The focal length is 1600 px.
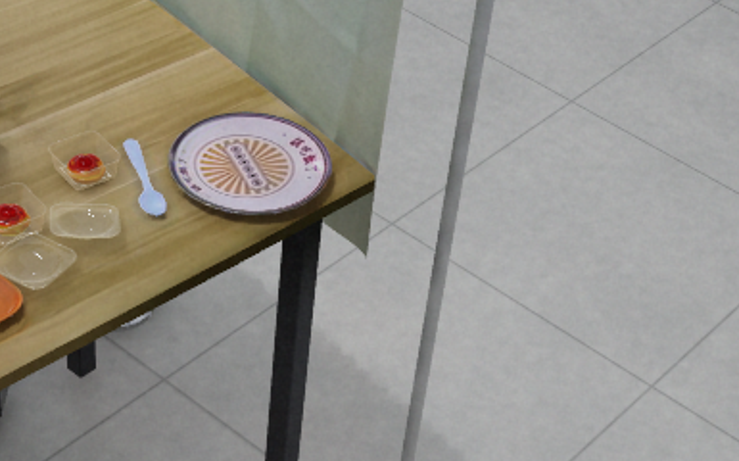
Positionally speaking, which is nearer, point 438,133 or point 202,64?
point 202,64

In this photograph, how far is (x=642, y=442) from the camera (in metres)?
2.682

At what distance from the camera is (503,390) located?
2.745m

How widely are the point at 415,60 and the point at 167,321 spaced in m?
0.983

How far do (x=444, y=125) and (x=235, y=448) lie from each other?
100.1cm

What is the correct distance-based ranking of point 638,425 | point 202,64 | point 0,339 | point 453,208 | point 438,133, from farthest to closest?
point 438,133
point 638,425
point 202,64
point 453,208
point 0,339

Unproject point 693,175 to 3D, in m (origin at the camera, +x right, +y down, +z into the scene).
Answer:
(0.665, -0.112, 3.272)

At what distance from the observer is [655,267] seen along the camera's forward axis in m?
3.036

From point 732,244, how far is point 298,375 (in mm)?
1278

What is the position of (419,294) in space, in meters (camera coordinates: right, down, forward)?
(0.091, 0.117, 2.912)

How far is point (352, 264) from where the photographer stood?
295.9cm

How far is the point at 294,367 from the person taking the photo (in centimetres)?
211.4

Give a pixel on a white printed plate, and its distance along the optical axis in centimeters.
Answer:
[214,160], 194.9 centimeters

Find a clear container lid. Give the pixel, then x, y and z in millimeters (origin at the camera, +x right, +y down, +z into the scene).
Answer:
(29,250), at (-378, 23, 1787)

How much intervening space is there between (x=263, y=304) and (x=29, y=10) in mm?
853

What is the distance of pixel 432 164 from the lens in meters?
3.215

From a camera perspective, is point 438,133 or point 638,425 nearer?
point 638,425

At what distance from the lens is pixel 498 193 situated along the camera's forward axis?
316.4cm

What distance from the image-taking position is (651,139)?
11.006ft
